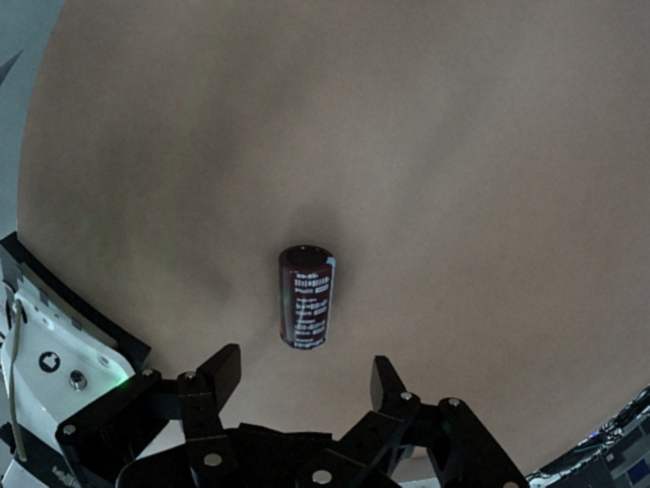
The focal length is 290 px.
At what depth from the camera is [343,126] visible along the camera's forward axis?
146 millimetres

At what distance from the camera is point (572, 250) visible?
17.6 cm

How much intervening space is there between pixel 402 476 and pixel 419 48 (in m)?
0.48

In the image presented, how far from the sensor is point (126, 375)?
0.636 ft

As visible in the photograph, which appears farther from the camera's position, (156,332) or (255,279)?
(156,332)

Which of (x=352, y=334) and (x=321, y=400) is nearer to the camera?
(x=352, y=334)

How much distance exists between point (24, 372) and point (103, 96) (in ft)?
0.79

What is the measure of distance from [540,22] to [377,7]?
10.7cm

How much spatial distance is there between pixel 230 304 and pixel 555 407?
483 mm

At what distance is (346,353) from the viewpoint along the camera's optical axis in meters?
0.22

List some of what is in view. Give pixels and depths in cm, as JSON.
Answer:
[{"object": "maroon electrolytic capacitor", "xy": [308, 310], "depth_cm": 16.1}]

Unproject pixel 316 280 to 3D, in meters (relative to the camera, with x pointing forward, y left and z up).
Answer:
(0.153, 0.005, -0.019)

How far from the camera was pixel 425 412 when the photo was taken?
0.315 ft

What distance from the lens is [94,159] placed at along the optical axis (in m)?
0.15

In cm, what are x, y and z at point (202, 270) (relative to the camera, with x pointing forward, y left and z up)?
(19.0, 8.6, -1.9)

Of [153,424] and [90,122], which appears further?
[90,122]

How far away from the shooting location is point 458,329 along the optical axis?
211 millimetres

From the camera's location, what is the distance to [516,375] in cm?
24.6
